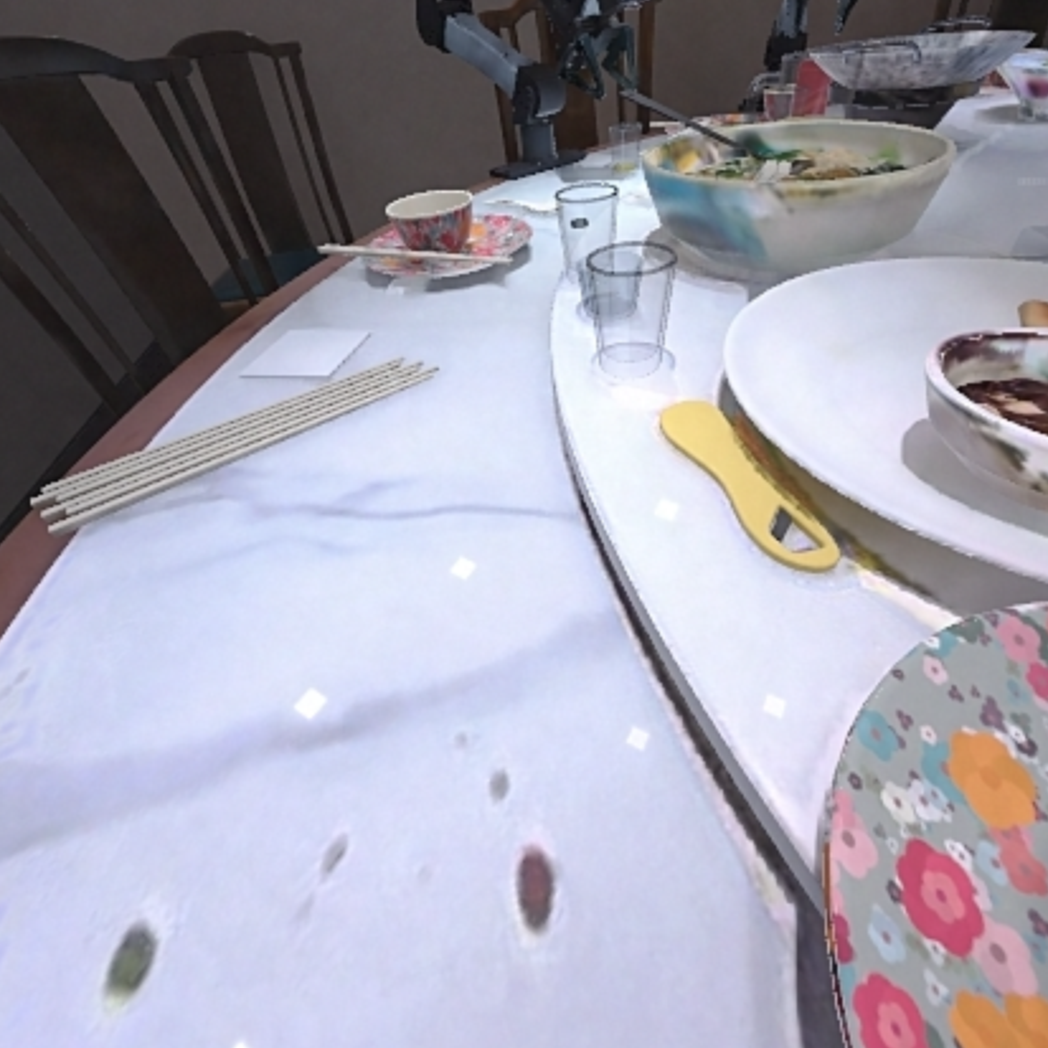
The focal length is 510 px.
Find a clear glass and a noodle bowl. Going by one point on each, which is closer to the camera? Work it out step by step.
Clear glass: at (625, 310), depth ≈ 30.5 cm
Noodle bowl: at (884, 186), depth ≈ 37.0 cm
Comparison: 30.5 < 37.0
Closer: clear glass
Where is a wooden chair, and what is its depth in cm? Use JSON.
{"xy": [69, 168], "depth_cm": 82.6}
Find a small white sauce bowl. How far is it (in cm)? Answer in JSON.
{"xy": [1001, 399], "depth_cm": 23.0}
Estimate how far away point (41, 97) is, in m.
0.792
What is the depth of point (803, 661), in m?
0.188
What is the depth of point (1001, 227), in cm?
47.9
